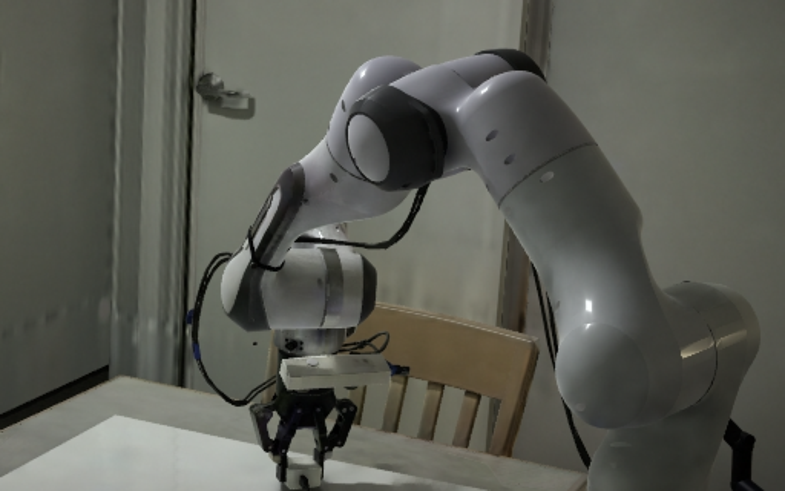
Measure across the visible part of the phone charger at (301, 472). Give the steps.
True span: about 4.5 cm
Edges: (287, 472), (321, 472)
Span in pixels = 321 - 287 = 34 px
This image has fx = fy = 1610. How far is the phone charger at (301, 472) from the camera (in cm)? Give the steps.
Distance from the camera = focal length * true span / span in pixels = 1610 * 4.5 / 34 = 213.1 cm
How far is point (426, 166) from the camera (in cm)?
153.0
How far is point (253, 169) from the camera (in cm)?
389.2
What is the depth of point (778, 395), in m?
3.58
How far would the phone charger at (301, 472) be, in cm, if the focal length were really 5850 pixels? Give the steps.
Distance from the camera = focal length * true span / span in pixels = 5850 * 4.5 / 34 = 774.3 cm
